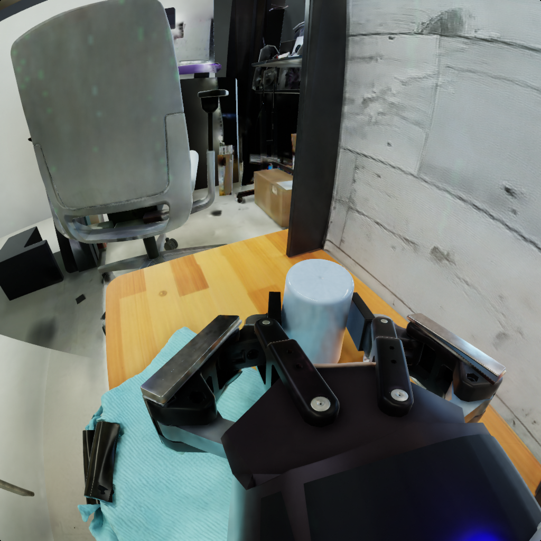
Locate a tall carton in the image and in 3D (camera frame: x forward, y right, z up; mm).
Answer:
(227, 162), at (1775, -307, 780)

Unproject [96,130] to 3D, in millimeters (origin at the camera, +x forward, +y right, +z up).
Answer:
(463, -410, 329)

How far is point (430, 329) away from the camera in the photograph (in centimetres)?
10.6

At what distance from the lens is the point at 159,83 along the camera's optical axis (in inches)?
18.12

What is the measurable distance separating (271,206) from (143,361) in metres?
1.472

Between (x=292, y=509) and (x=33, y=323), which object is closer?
(x=292, y=509)

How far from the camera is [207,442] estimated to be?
6.9 cm

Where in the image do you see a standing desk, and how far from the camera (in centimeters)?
[279, 63], 112.4 centimeters

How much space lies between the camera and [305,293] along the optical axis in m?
0.132

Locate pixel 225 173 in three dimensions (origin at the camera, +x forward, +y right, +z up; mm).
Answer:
(1823, -328, 715)

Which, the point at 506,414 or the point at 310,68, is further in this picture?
the point at 310,68

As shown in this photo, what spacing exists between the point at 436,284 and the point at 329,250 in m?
0.132

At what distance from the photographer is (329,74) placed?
183 millimetres

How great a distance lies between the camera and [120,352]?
183 mm

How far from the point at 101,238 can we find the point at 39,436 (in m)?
0.714

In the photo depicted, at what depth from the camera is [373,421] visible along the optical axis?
2.62 inches

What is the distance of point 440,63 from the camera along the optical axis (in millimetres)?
110

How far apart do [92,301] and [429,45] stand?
133.4 cm

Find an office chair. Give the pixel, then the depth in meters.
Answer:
(124, 111), 0.462 meters

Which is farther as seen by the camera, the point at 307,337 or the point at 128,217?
the point at 128,217
